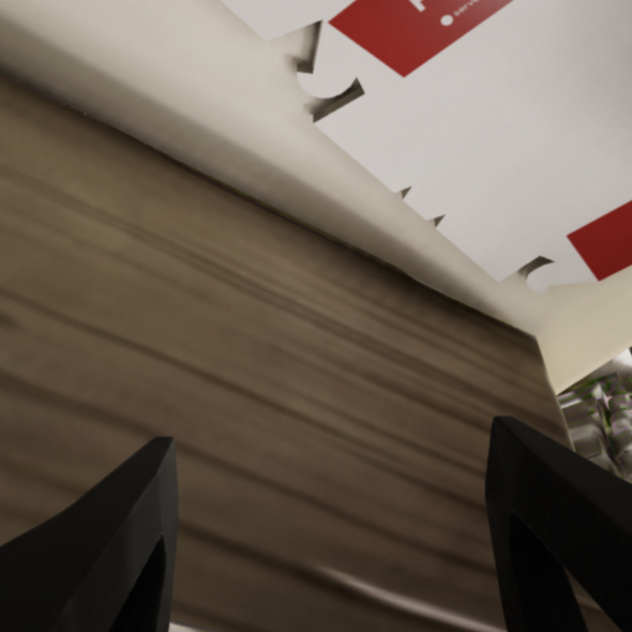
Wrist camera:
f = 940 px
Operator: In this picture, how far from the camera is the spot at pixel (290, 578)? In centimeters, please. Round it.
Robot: I'd estimate 33 cm.
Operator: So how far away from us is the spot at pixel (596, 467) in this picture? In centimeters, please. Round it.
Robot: Depth: 11 cm.
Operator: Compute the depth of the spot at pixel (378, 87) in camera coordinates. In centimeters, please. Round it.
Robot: Estimated at 39 cm.
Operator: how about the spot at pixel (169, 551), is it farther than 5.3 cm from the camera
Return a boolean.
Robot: true
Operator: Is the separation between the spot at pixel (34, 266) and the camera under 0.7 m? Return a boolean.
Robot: true
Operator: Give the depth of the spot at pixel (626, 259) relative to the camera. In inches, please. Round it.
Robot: Estimated at 19 in.
